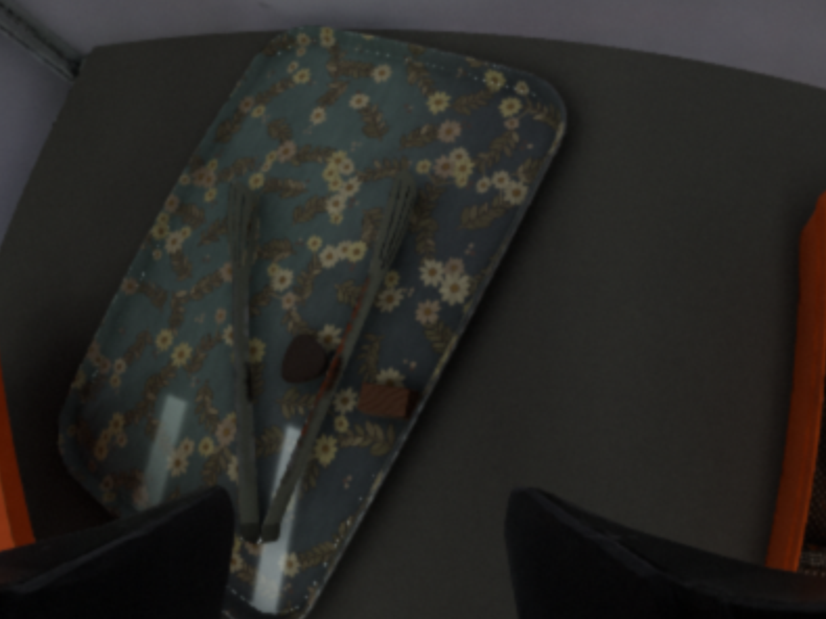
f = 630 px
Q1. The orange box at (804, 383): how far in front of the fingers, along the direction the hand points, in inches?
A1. Estimated 6.2 inches.

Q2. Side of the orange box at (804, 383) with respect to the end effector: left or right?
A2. Right!

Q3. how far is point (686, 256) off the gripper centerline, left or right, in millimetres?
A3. Roughly 199 millimetres to the right.

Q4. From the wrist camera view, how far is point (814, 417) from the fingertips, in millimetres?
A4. Estimated at 284 millimetres.

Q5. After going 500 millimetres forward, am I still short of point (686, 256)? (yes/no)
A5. no

